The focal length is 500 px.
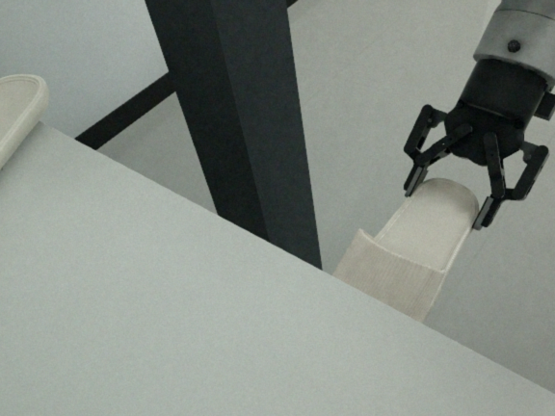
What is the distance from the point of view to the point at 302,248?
1.066 m

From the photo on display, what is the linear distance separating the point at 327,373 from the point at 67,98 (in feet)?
5.687

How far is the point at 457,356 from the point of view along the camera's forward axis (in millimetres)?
209

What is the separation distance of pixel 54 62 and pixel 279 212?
3.687 feet

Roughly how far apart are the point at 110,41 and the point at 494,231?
1407 mm

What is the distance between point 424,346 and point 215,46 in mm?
548

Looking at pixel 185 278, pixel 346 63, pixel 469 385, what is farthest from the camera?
pixel 346 63

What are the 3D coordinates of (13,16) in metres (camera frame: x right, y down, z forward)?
(-0.795, -0.575, 1.469)

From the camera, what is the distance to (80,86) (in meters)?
1.728

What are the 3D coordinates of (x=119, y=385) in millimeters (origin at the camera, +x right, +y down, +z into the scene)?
(-71, 80, 221)

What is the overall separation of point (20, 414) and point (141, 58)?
6.041ft

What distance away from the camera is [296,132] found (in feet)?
2.874

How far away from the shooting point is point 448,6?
2.214 meters

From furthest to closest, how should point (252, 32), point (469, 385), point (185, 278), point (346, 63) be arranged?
point (346, 63)
point (252, 32)
point (185, 278)
point (469, 385)

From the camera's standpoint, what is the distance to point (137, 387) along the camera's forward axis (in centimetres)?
21.9

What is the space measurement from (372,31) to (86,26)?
1180 mm

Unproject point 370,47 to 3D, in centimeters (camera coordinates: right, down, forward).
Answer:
(38.4, -66.5, 207.5)

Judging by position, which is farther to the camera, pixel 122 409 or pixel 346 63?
pixel 346 63

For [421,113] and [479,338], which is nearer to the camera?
[421,113]

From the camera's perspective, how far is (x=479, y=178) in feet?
4.858

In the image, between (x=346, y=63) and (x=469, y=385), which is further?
(x=346, y=63)

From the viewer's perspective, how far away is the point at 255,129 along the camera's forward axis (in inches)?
30.76

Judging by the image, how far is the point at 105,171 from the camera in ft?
1.080
